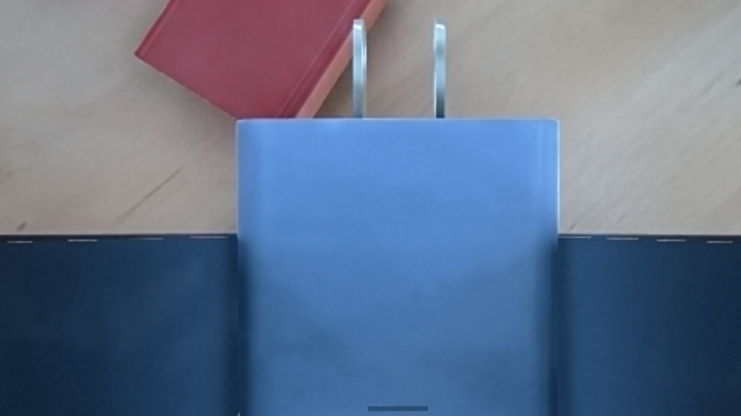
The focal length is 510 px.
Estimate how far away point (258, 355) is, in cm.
6.8
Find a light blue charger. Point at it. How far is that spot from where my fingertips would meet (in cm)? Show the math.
Where the fingertips would meet: pixel (395, 257), depth ≈ 8.9 cm
Light blue charger: pixel (385, 282), depth ≈ 6.8 cm
Ahead = object depth − fingertip depth = 6.8 − 8.9 = -2.1 cm
Right of the fingertips ≈ 0.0 cm
Down from the fingertips ≈ -0.1 cm
Distance = √(ahead² + right² + down²) = √((-2.1)² + 0.0² + (-0.1)²) = 2.1 cm
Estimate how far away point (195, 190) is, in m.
0.147
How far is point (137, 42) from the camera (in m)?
0.146
